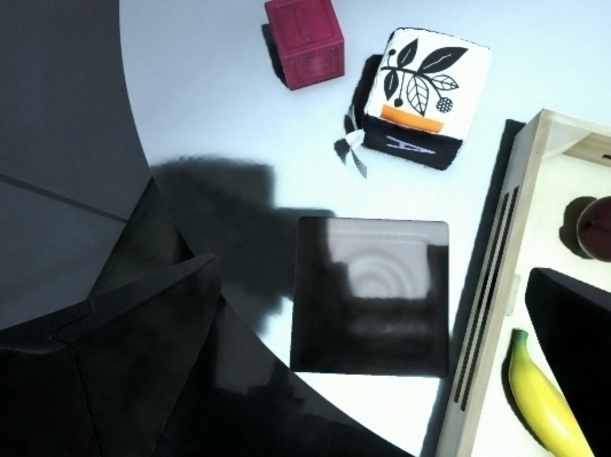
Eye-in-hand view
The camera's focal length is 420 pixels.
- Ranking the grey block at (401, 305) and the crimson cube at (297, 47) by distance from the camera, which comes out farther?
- Probably the crimson cube.
